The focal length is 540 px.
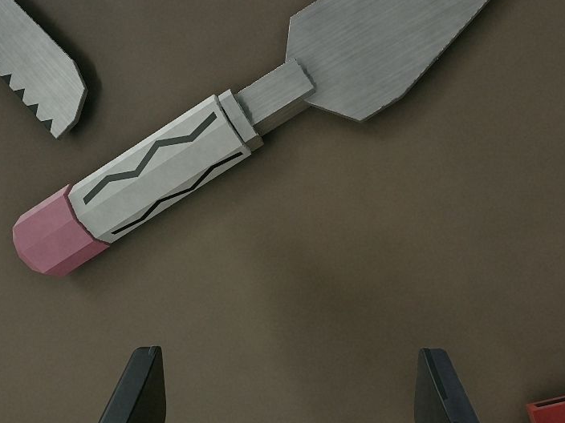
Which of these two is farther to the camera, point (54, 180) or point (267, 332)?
point (54, 180)

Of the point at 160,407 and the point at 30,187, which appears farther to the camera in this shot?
the point at 30,187

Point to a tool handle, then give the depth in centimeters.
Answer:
(179, 145), 20.6 centimeters

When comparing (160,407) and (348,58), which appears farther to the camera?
(348,58)

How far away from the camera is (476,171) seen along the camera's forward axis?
0.201 m

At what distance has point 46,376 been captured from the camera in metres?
0.228

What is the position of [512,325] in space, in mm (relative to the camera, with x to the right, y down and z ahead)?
(77, 38, 180)

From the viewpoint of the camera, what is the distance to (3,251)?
0.818 ft

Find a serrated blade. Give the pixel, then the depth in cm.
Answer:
(65,98), 24.6 cm

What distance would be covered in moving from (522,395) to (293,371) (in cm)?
7.7

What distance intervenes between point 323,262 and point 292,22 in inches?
3.88

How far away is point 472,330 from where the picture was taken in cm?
18.3

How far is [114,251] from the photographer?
0.234 m

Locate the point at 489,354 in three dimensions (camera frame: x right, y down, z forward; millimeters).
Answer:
(69, 48, 179)

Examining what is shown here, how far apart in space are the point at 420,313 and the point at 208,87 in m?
0.132

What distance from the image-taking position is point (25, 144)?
26.1 centimetres

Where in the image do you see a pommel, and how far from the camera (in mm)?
[54, 252], 213 mm

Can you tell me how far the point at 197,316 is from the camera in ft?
0.711

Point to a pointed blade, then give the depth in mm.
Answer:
(355, 71), 209 mm

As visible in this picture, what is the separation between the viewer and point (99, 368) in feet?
0.731

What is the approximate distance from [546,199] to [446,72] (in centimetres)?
6.2
